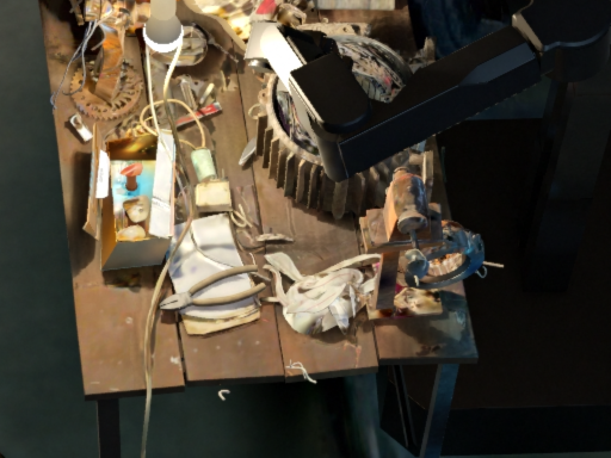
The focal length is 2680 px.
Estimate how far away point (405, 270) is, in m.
4.203
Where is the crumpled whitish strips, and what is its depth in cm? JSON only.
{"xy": [312, 307], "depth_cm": 427.2}
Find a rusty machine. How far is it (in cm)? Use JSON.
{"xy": [403, 211], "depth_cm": 397.3}
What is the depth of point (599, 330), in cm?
490.3
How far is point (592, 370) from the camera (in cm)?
486.2
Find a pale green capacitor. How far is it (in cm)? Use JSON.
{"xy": [203, 173], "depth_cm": 441.3}
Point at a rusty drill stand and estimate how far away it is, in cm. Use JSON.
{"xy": [115, 17], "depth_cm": 430.3}
